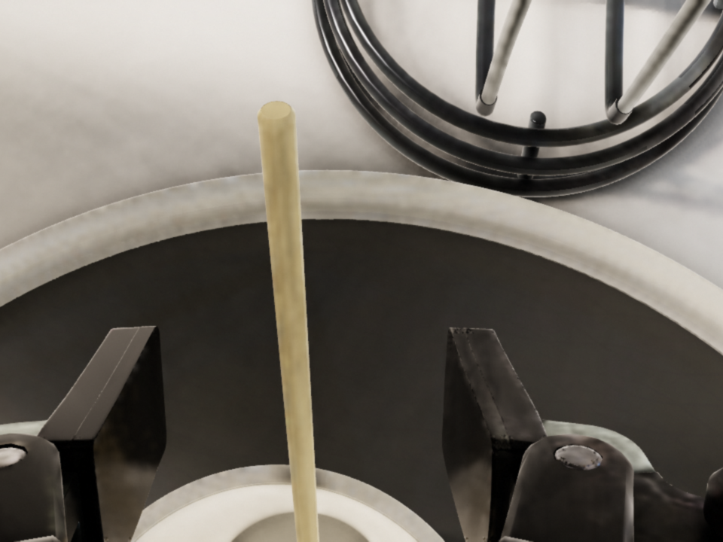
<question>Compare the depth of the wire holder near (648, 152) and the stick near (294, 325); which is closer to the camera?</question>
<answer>the stick</answer>
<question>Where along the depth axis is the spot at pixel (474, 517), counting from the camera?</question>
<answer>around 115 millimetres</answer>
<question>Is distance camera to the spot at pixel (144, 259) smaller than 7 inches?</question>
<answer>no</answer>
